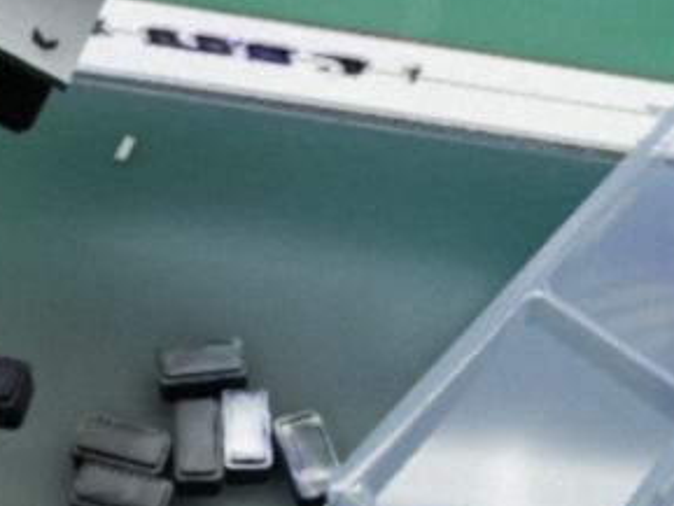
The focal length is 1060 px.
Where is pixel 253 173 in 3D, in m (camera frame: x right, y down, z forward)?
(-0.030, -0.028, 0.388)

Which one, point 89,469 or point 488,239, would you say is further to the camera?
point 488,239

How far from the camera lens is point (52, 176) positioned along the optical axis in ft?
1.233

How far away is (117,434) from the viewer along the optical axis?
0.989ft

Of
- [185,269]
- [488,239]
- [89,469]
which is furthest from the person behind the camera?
[488,239]

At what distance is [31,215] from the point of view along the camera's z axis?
0.364 m

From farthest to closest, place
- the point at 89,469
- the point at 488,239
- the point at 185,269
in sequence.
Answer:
the point at 488,239, the point at 185,269, the point at 89,469

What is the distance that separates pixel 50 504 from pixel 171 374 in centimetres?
5.1

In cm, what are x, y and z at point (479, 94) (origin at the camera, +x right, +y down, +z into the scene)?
(5.6, -6.2, 42.2)

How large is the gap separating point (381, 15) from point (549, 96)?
78 mm

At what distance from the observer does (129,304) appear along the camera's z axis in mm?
346

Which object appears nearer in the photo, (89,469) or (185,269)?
(89,469)

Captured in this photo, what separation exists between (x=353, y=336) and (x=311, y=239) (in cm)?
4.3

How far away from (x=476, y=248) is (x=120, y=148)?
13.2cm

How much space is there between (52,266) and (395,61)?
6.24 inches

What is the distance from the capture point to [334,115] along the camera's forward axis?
409 mm

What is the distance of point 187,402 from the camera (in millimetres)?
311

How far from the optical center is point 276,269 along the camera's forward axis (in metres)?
0.362

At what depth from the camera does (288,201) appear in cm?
38.2

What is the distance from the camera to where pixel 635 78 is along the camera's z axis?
0.442 m

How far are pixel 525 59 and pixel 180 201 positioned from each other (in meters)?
0.159

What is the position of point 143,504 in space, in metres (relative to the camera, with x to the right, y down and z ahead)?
(-0.054, 0.070, 0.289)

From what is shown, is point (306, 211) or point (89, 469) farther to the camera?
point (306, 211)
